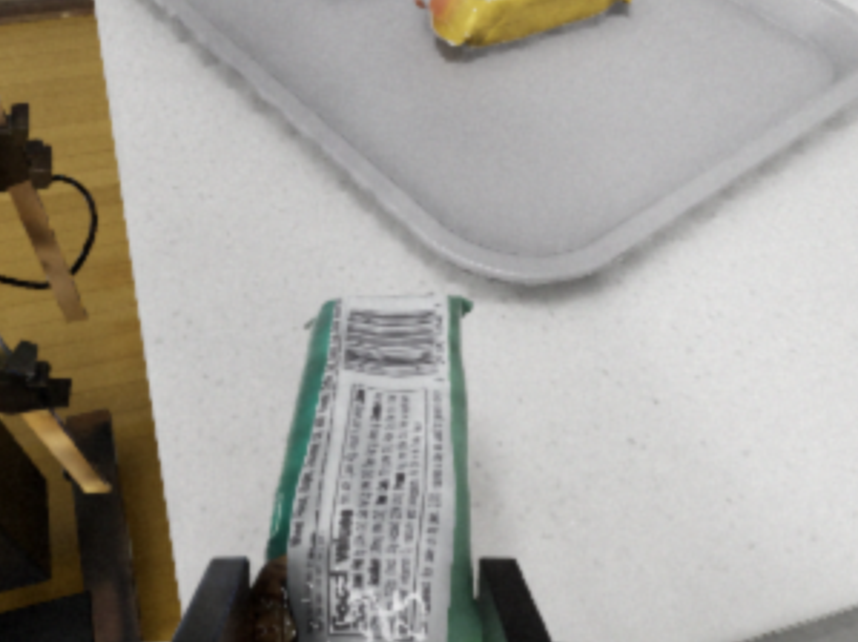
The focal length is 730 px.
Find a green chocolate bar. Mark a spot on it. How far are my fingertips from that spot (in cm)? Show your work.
Where the fingertips would meet: pixel (363, 601), depth ≈ 14.3 cm
Green chocolate bar: pixel (394, 534), depth ≈ 14.1 cm
Forward = object depth − fingertip depth = 14.1 − 14.3 = -0.2 cm
Right of the fingertips ≈ 0.6 cm
Down from the fingertips ≈ -1.3 cm
Total distance = √(forward² + right² + down²) = √((-0.2)² + 0.6² + (-1.3)²) = 1.4 cm
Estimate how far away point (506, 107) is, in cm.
36.9
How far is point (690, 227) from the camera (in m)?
0.331
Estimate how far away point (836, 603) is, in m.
0.238
